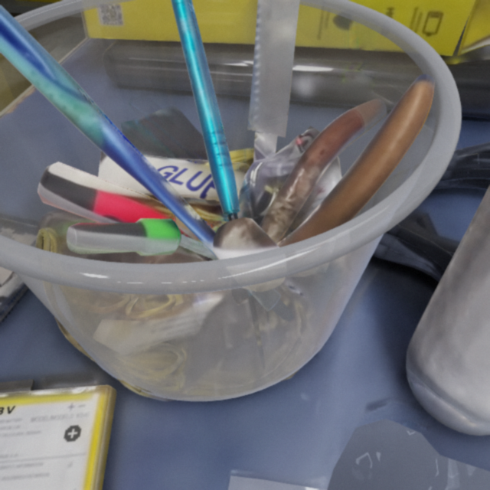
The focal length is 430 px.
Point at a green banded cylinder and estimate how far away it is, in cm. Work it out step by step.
Pixel: (104, 239)
Edges: (141, 255), (143, 218)
Size in pixels = √((143 − 141)² + (255 − 218)²) = 37 px
Actual size ≈ 1.1 cm
Depth = focal length × actual size / size in pixels = 430 × 1.1 / 37 = 12.8 cm
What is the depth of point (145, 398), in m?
0.158
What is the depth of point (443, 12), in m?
0.252
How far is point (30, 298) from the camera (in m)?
0.189
